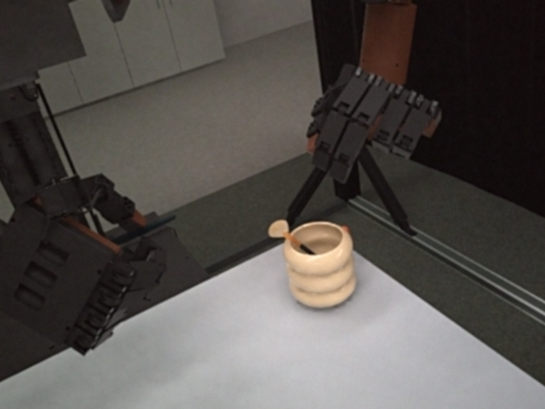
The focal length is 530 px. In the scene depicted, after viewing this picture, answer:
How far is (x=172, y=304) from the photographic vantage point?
34.23 inches

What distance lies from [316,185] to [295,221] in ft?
0.558

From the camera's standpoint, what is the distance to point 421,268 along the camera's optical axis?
70.59 inches

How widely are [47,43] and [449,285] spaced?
4.446 ft

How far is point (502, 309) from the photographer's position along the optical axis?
157.6 cm

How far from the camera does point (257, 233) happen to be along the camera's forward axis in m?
2.145

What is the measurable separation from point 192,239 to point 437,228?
3.191 feet

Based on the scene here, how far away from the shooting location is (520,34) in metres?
1.681

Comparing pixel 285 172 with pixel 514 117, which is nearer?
pixel 514 117

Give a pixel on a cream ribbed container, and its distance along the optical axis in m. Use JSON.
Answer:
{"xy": [327, 273], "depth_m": 0.765}

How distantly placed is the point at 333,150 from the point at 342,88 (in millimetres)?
144

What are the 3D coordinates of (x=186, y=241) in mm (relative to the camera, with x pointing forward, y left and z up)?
(2180, 354, -153)

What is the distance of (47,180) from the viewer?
1279mm

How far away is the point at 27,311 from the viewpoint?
59.3cm

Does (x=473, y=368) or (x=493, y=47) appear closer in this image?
(x=473, y=368)

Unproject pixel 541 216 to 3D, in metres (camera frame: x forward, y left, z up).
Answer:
(1.921, -0.983, -0.045)

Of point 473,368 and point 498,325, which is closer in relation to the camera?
point 473,368

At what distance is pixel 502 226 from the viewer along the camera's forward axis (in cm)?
191.3
